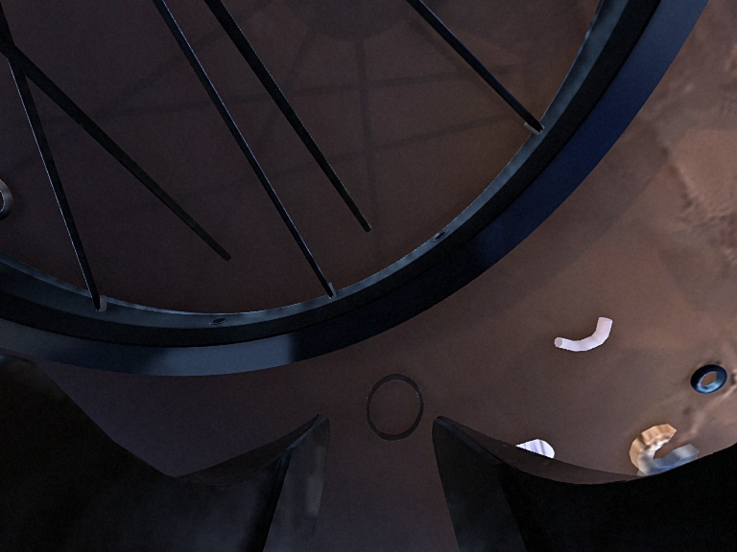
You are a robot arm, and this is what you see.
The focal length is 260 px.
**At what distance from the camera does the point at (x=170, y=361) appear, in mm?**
That's 84 mm.

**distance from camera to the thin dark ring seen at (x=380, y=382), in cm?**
Looks like 11.5 cm.

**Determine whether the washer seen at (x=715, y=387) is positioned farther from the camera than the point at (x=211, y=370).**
yes

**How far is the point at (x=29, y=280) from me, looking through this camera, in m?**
Estimated at 0.095 m.

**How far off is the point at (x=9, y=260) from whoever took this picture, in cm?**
Depth: 9.9 cm.

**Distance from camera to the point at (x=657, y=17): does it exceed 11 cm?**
no

